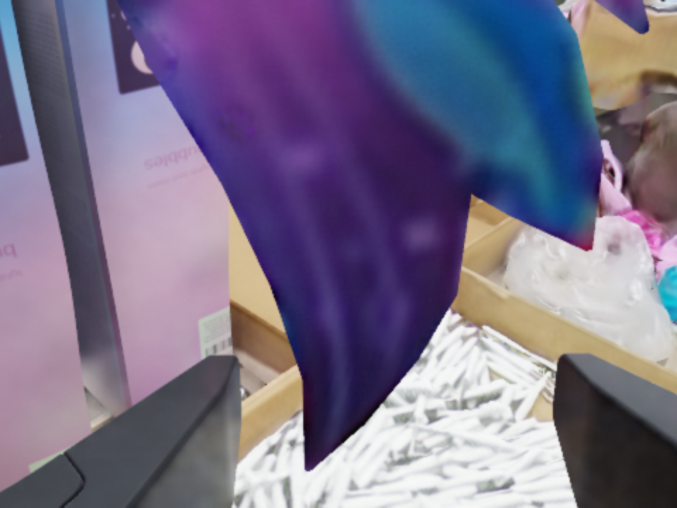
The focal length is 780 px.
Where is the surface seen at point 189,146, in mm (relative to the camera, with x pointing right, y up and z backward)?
(-103, 75, -542)

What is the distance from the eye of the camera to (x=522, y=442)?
0.614m

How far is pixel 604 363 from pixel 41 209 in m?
0.391

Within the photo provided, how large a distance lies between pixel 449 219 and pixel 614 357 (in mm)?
579

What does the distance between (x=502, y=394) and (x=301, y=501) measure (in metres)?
0.201

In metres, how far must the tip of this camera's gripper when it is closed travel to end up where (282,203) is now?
0.031

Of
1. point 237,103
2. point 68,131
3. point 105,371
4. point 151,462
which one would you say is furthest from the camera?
point 105,371

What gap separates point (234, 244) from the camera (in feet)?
2.824

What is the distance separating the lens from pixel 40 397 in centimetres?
49.5

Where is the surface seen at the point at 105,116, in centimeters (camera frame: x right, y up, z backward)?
(-14.3, 8.4, -48.1)

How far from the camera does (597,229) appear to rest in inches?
30.90

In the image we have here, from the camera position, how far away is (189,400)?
0.290 feet

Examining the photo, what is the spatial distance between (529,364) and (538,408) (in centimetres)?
5.7

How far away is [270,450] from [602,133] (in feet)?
1.928

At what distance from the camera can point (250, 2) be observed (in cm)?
9.6

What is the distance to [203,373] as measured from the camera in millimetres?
98

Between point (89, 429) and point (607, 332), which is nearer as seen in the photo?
point (89, 429)

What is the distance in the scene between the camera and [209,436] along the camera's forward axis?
87 millimetres

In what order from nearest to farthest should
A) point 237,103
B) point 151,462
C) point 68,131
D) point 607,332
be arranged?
point 151,462, point 237,103, point 68,131, point 607,332

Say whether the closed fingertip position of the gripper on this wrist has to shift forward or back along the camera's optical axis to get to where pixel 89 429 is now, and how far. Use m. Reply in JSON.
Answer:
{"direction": "forward", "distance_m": 0.415}

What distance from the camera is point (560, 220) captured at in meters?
0.116

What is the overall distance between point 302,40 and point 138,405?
0.159 feet

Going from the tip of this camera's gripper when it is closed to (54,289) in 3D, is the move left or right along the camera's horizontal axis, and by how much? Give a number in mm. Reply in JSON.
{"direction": "left", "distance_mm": 177}

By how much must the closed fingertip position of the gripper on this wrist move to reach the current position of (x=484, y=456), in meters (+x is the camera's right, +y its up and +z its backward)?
(0.101, -0.133, -0.479)

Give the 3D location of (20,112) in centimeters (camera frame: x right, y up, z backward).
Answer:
(-16.4, 7.3, -40.3)

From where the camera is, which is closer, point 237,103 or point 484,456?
point 237,103
